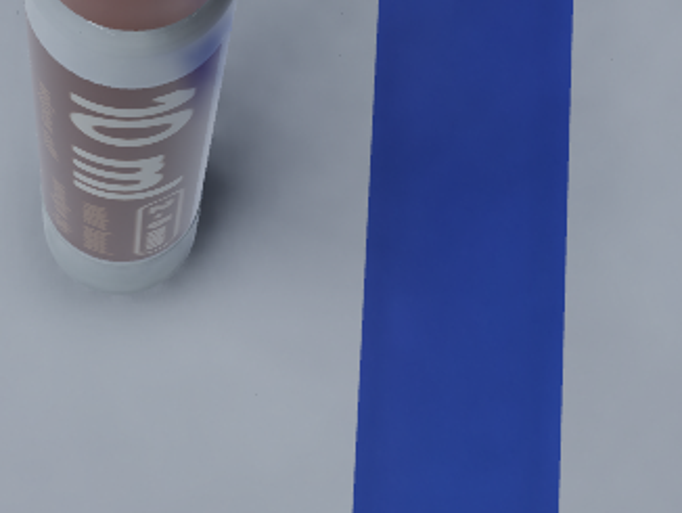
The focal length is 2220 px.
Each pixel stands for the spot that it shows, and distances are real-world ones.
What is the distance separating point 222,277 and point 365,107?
0.027 meters

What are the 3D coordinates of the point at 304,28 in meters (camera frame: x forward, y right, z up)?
(0.265, -0.004, 0.027)

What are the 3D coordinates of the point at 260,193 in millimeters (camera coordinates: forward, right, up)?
(260, -9, 7)

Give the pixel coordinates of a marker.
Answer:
(120,214)

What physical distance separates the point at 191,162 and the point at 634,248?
0.242 ft

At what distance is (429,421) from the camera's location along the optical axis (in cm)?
25.6

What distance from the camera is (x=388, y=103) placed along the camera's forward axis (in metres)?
0.264

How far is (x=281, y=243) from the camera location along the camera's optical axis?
0.850 ft

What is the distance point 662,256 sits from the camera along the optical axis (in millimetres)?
264

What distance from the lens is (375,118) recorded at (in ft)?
0.865

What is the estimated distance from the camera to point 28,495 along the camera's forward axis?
0.250 m

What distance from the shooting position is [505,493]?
0.256 meters

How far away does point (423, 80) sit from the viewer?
26.5 cm
